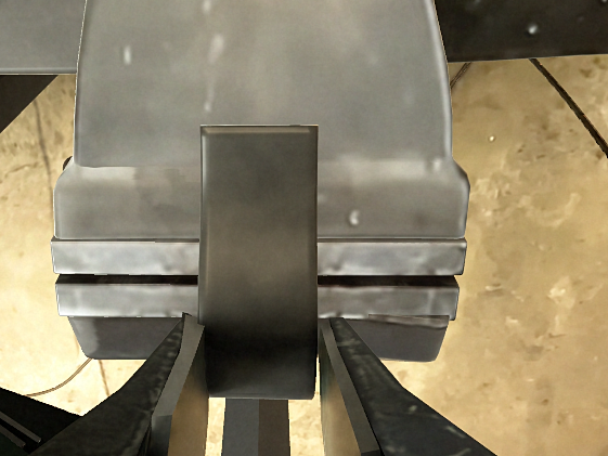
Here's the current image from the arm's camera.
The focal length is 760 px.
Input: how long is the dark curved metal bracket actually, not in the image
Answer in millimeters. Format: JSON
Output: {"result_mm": 52}
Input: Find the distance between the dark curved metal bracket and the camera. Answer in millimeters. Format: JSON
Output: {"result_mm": 142}
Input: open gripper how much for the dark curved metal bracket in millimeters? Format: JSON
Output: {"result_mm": 22}
